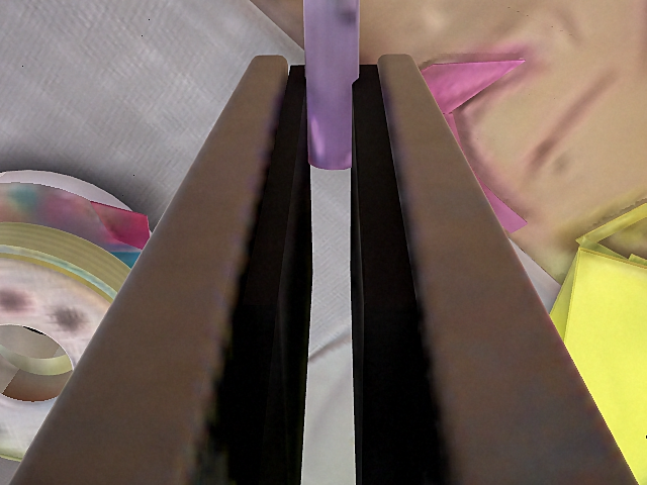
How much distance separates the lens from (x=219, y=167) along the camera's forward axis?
0.058 metres

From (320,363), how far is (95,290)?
0.186 ft

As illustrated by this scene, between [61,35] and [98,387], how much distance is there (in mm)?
115

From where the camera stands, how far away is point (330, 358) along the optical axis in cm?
17.0

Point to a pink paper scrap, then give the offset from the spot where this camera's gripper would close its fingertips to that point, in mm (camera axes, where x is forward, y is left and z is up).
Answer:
(457, 79), offset (44, -23, 21)

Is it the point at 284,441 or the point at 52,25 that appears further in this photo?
the point at 52,25

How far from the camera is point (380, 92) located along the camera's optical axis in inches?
3.03

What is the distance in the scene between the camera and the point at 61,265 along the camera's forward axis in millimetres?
135

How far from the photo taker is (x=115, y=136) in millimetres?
145

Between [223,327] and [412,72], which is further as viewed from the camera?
[412,72]

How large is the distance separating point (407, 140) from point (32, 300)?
3.86 inches

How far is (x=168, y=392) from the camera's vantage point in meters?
0.035

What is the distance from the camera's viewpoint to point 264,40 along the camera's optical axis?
135 millimetres

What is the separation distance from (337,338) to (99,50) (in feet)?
0.255

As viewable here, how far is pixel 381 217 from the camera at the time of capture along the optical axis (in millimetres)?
52

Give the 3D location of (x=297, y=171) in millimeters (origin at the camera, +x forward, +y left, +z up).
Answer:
(65, 2, 6)

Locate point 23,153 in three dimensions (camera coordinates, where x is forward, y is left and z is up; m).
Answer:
(0.147, 0.058, 0.017)

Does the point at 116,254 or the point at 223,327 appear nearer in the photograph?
the point at 223,327
